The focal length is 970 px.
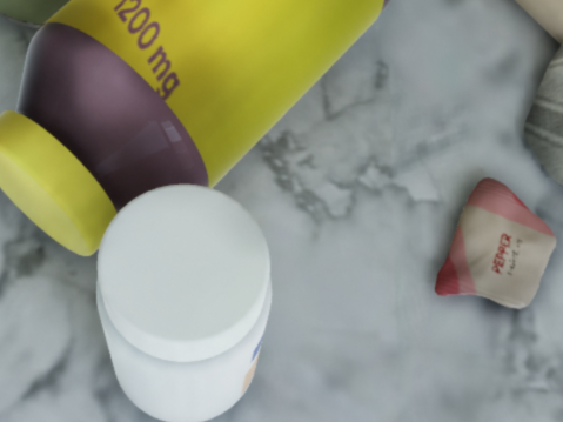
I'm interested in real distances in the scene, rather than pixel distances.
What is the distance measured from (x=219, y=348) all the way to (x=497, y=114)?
188 mm

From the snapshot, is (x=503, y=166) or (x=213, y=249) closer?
(x=213, y=249)

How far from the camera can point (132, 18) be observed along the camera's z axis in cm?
31.1

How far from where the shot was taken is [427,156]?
391 millimetres

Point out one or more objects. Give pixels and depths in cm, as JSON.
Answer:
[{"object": "small white bottle", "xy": [199, 320], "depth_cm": 25.7}, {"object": "small packet", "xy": [490, 226], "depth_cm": 37.2}]

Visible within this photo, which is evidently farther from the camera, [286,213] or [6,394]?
[286,213]

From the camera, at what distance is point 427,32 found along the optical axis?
415mm

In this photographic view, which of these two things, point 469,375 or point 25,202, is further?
point 469,375

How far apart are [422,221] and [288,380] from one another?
8.2 cm

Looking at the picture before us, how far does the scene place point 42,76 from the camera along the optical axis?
31.4cm

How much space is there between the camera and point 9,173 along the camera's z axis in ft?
1.041

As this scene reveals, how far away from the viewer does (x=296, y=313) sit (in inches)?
14.17

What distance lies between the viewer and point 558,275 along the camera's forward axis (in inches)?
14.76

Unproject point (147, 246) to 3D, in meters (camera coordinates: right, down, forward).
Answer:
(-0.037, 0.010, 0.264)

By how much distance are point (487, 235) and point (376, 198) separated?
0.044 meters

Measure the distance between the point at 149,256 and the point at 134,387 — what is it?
6.4 cm

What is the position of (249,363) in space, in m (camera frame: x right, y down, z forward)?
(-0.010, 0.048, 0.303)

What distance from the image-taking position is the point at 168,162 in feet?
1.031
